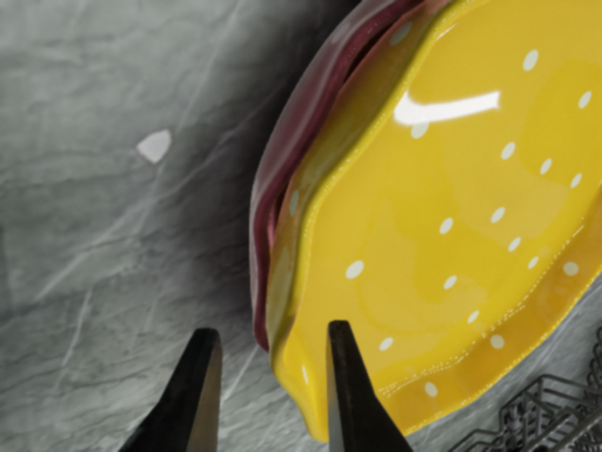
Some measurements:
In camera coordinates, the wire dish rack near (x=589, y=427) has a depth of 36 centimeters.
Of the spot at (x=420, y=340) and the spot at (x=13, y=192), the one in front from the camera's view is the spot at (x=13, y=192).
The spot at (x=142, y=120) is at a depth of 15 centimeters.
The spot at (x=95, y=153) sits 15 centimeters from the camera.
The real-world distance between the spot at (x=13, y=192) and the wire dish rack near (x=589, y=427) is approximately 36 centimeters.
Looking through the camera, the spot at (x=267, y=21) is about 15 centimeters away.
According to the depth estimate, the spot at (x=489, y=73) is 17 centimeters from the camera.
